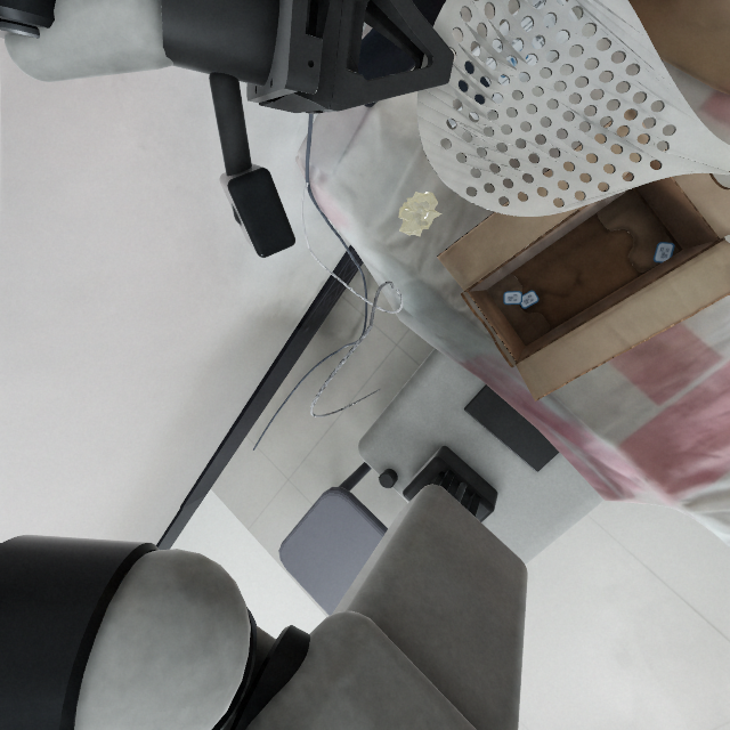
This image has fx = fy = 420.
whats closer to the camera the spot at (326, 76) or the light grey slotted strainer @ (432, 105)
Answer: the spot at (326, 76)
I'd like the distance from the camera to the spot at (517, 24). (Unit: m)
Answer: around 0.241 m
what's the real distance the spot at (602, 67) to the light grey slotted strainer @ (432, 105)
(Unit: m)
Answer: around 0.102 m
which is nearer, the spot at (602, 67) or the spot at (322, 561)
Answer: the spot at (602, 67)
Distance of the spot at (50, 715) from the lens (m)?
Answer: around 0.147 m
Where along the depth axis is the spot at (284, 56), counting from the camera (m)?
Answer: around 0.173 m
